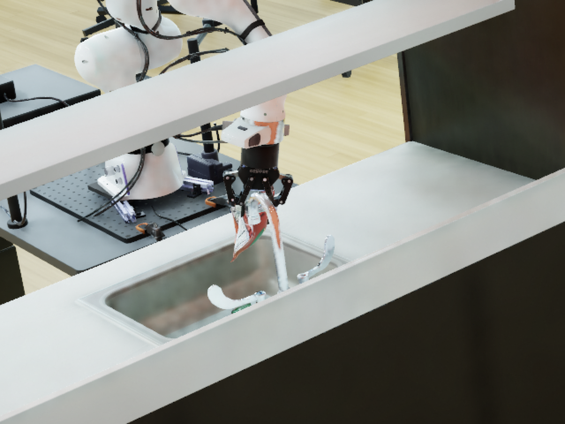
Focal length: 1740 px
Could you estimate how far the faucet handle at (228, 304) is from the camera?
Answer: 3.26 metres.
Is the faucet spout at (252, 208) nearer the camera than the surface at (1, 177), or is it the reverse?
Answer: The surface at (1, 177).
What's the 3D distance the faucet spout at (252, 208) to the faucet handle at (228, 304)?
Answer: 0.19 metres.
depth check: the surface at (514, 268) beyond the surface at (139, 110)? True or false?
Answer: True.
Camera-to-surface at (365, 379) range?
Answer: 3.35 metres.
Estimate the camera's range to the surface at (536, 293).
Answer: 3.59 metres.
